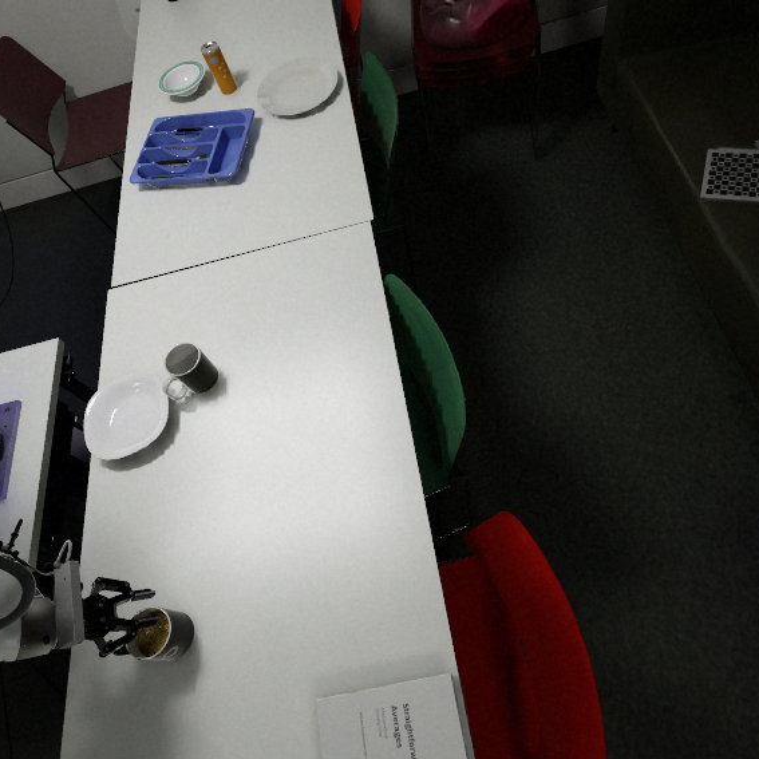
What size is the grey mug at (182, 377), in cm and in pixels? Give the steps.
Actual size: about 12.4 cm
Edges: (166, 394), (205, 354)
Size in the image = sqrt((205 - 166)^2 + (394 - 354)^2) = 56 px
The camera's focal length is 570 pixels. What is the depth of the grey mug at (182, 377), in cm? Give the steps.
Distance from the camera = focal length * actual size / size in the image = 570 * 12.4 / 56 = 126.2 cm
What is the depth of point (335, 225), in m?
1.512
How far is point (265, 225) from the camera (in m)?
1.559
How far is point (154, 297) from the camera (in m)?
1.514
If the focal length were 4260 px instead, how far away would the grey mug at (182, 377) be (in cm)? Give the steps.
Distance from the camera = focal length * actual size / size in the image = 4260 * 12.4 / 56 = 943.3 cm
